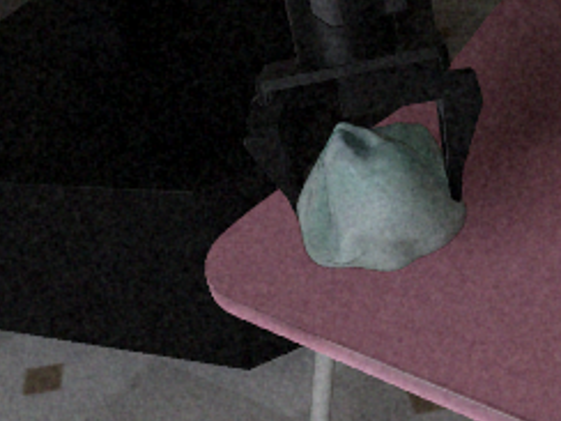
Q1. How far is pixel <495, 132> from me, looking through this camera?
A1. Approx. 70.6 centimeters

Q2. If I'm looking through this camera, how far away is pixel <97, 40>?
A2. Approx. 99.1 centimeters

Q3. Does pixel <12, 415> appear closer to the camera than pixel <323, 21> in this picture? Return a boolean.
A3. False

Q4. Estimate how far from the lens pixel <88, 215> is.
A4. Approx. 81.9 centimeters

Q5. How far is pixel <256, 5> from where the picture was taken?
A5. Approx. 108.5 centimeters

